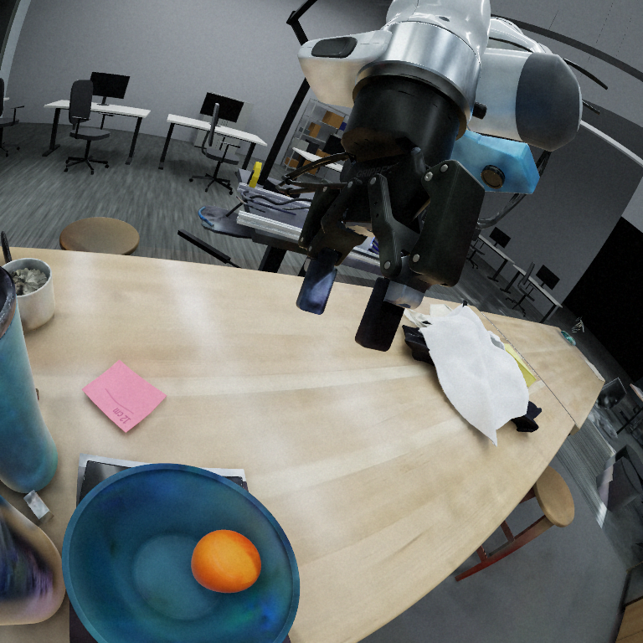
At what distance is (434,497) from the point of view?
1.166 feet

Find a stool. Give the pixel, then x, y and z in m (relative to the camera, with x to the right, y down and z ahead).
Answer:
(558, 500), at (1.063, 0.800, 0.963)

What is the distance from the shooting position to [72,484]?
18.8 centimetres

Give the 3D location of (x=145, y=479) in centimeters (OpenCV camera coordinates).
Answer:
(-9.5, 8.5, 13.7)

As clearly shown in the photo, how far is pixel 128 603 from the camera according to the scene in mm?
98

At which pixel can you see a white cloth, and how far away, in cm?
(478, 361), 56.8 cm

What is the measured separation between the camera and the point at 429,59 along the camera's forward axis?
0.446ft

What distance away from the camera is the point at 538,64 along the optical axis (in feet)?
0.508

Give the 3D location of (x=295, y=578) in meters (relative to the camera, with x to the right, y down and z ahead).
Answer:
(-0.013, 0.133, 0.125)

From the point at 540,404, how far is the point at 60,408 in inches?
40.77

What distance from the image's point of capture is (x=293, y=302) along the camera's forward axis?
1.880 feet

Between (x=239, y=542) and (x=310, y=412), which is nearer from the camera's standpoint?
(x=239, y=542)

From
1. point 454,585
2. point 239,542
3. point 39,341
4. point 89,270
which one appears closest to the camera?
point 239,542

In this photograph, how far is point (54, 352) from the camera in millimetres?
268

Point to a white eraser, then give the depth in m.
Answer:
(33,501), 0.146 m

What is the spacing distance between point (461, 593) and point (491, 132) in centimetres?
188.2

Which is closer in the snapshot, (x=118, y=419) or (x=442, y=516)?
(x=118, y=419)

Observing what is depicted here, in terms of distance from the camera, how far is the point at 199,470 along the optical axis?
0.152 m

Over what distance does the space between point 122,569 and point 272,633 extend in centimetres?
9.2

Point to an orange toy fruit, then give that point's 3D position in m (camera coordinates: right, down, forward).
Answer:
(219,568), at (-0.050, 0.121, 0.115)

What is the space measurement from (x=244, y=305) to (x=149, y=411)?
0.835 feet

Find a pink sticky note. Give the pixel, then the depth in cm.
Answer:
(124,386), 29.0 cm
